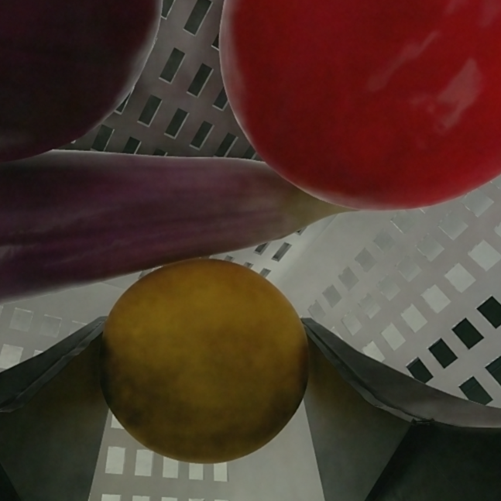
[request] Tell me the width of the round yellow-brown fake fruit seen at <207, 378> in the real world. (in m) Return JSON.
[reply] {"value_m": 0.056}
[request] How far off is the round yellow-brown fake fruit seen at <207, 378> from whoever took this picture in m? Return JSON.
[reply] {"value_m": 0.100}
